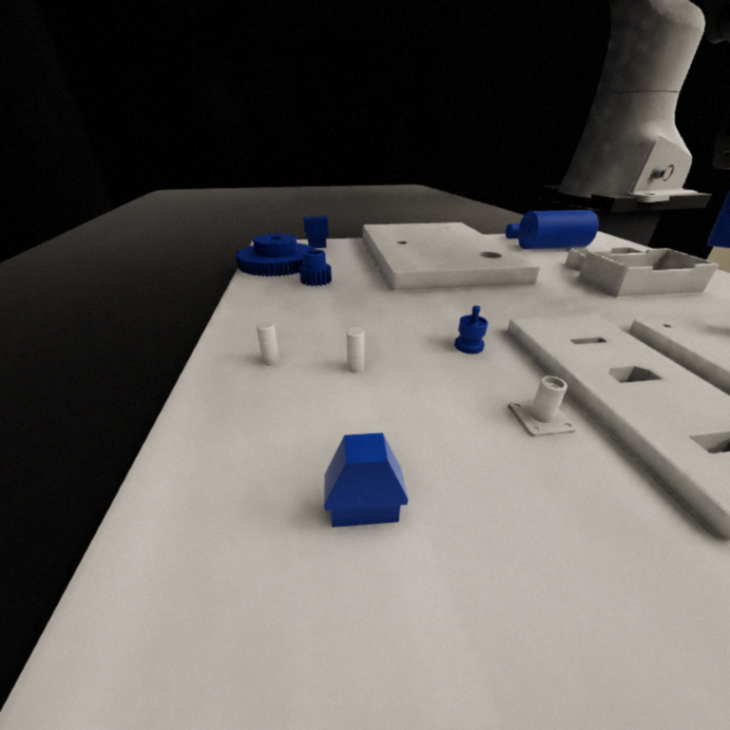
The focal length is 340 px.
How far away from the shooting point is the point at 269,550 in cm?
8.6

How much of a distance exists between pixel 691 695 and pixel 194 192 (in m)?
0.85

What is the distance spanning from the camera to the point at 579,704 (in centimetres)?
6.3

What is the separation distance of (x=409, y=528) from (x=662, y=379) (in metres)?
0.12

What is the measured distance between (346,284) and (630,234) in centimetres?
61.4

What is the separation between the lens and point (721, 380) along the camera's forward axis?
0.467ft

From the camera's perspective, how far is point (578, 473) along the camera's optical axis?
0.11 metres

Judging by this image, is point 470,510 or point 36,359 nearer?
point 470,510

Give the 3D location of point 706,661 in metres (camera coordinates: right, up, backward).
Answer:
(0.068, -0.059, -0.068)

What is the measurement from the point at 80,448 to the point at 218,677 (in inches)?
3.84

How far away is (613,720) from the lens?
6.1 cm

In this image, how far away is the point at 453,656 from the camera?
0.225 feet

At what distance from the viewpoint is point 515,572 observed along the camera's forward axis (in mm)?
82

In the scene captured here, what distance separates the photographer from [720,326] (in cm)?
17.4

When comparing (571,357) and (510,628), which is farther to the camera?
(571,357)

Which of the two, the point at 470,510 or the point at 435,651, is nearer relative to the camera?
the point at 435,651

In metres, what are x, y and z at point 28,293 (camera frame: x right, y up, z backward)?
(-0.238, 0.051, -0.243)
